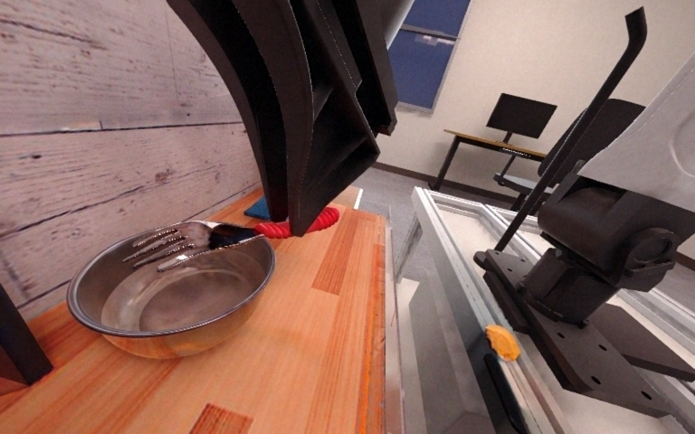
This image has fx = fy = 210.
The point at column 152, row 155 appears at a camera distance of 199 millimeters.
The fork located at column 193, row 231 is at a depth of 100 millimeters.
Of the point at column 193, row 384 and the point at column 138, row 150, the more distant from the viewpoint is the point at column 138, row 150.
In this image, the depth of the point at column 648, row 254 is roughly 173 millimeters.
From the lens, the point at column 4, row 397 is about 115 millimeters away.
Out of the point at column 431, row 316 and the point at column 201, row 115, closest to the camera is the point at column 201, row 115.
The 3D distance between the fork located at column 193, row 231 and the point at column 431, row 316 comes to 582 millimeters.
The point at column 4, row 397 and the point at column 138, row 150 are 171 millimeters apart.
